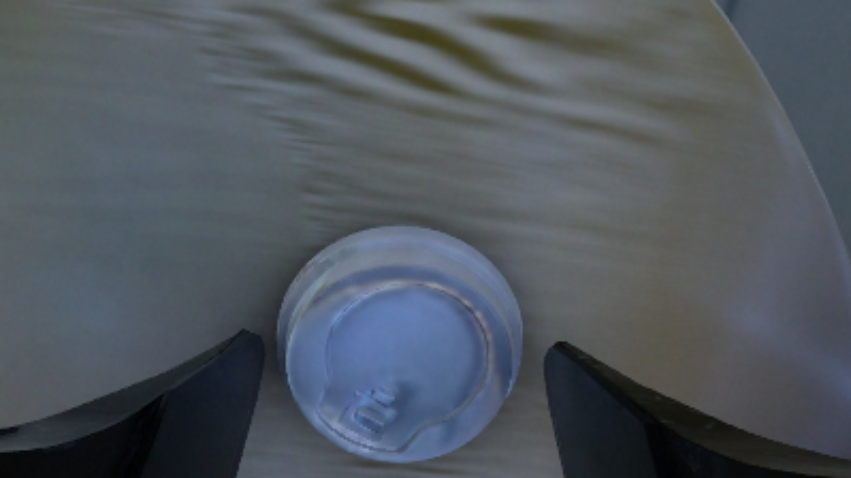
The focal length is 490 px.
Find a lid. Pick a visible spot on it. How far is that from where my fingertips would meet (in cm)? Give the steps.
Where the fingertips would meet: at (402, 334), depth ~ 14.3 cm
Lid: at (348, 338), depth ~ 14.6 cm
Ahead = object depth - fingertip depth = 14.6 - 14.3 = 0.3 cm
Right of the fingertips ~ -1.6 cm
Down from the fingertips ~ 0.1 cm
Total distance = sqrt(ahead**2 + right**2 + down**2) = sqrt(0.3**2 + (-1.6)**2 + 0.1**2) = 1.6 cm
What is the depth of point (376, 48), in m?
0.131
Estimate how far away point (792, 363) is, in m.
0.169
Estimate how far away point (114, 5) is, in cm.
12.7
